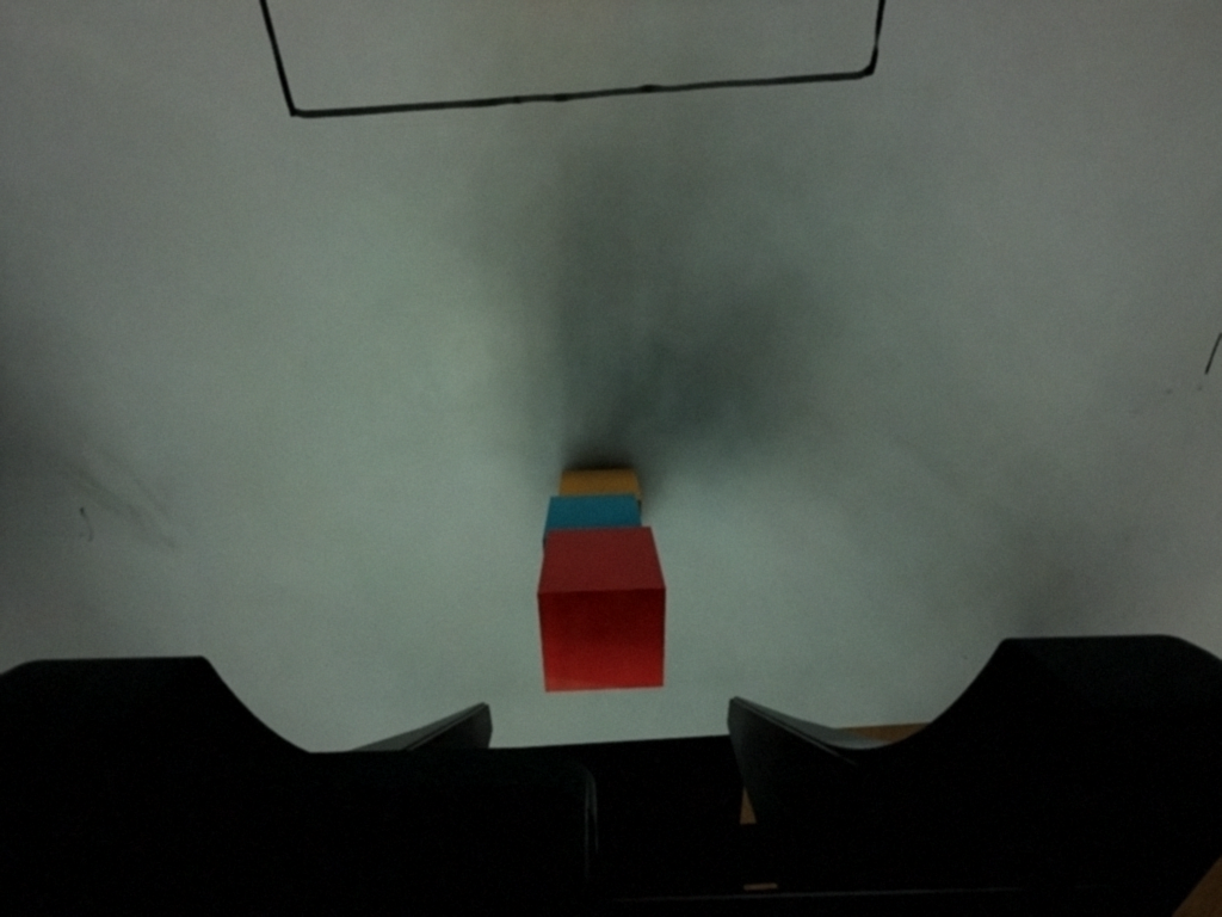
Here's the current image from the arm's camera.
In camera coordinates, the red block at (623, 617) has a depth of 5.9 in.
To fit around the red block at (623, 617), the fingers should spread 1.6 in.
